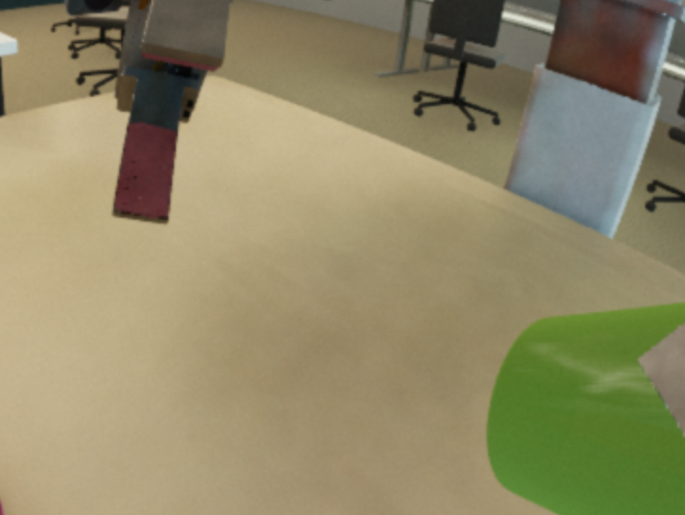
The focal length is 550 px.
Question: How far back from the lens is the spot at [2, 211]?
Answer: ~41.1 centimetres

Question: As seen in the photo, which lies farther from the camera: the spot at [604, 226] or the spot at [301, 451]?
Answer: the spot at [604, 226]

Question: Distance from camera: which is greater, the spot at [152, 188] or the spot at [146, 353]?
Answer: the spot at [146, 353]

